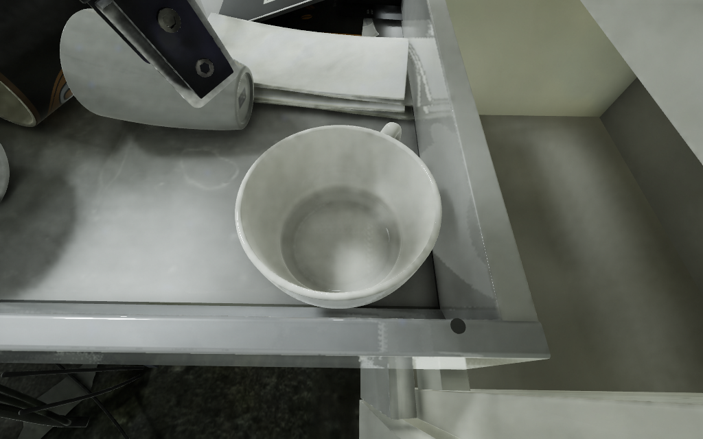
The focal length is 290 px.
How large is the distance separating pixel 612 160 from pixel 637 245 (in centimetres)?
20.5

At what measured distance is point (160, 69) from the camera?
0.090m

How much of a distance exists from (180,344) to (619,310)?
620mm

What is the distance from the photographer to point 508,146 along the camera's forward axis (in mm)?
642

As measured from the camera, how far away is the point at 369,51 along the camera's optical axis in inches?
10.56

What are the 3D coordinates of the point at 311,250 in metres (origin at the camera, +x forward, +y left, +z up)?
(0.183, 0.025, -0.019)

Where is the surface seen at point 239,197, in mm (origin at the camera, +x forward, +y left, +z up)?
(139, 53, 11)

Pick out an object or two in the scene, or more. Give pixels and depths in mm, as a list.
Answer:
- small white cup (312, 230): 189 mm
- white paper napkins (338, 61): 262 mm

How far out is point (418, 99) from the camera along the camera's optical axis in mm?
237

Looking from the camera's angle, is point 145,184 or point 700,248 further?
point 700,248

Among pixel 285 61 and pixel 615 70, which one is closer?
pixel 285 61

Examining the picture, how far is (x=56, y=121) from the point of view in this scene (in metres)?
0.243

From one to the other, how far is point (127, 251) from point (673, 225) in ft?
2.631

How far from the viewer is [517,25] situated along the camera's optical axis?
520 mm

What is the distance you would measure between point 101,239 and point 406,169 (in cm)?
20.0

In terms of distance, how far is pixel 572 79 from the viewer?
609 mm

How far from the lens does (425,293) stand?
177 millimetres

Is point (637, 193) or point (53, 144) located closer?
point (53, 144)
